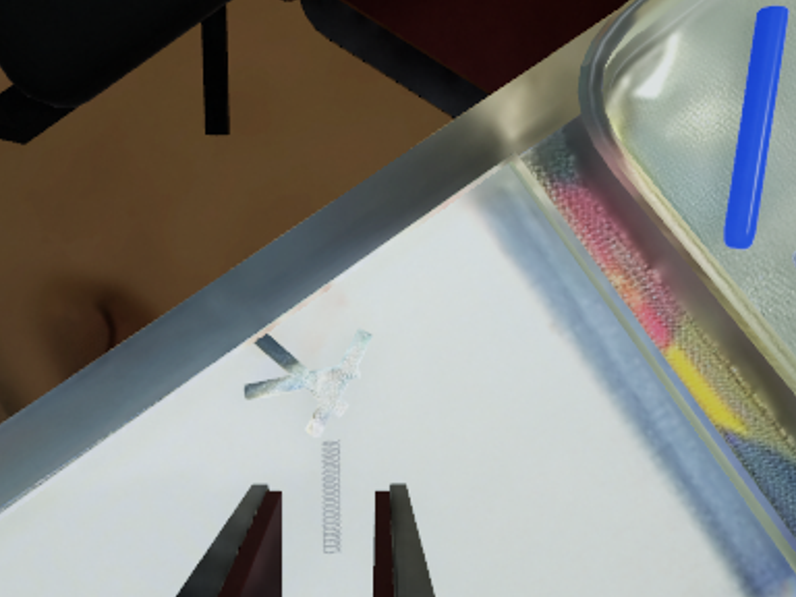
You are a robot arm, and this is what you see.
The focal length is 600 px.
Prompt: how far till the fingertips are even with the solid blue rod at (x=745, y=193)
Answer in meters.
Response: 0.015 m.

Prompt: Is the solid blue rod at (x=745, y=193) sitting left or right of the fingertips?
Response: Right.

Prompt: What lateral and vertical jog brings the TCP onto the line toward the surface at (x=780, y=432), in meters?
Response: 0.109 m right, 0.015 m up.

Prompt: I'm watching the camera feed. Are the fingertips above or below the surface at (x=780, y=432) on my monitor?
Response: Below.

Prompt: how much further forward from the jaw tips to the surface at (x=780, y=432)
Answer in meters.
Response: 0.026 m.

